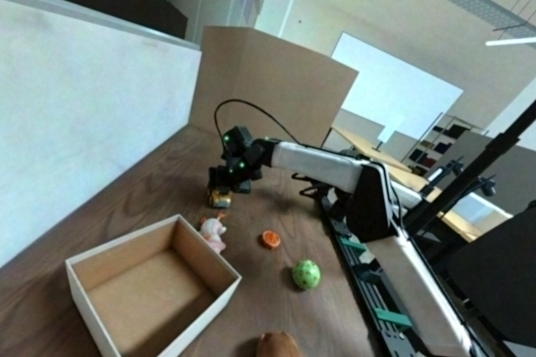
Input: What distance is there between the green patterned ball at (x=306, y=276) and the open box at (x=136, y=308)?
Output: 14 inches
Input: narrower than 1 inch, the green patterned ball at (x=306, y=276)?
Output: No
Input: depth check: the open box at (x=136, y=308) vs the green patterned ball at (x=306, y=276), which is farther
Output: The green patterned ball
